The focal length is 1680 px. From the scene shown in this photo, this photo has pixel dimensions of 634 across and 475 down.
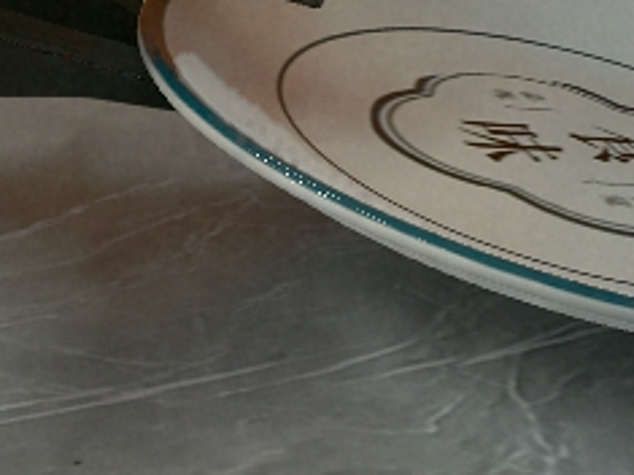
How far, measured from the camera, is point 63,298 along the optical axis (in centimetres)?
29.7

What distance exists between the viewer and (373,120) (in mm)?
321

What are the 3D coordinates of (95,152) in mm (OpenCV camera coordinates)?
(-48, -18, 361)

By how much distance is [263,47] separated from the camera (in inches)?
13.17

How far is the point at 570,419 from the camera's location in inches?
10.46

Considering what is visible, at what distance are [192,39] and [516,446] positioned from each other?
0.103 m

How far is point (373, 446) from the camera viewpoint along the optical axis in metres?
0.256

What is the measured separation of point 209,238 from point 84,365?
2.15 inches

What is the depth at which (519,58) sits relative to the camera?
374 millimetres

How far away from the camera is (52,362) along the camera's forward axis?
0.275 meters

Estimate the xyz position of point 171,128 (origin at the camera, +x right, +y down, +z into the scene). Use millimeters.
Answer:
(-33, -24, 376)

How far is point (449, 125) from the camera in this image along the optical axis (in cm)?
32.7
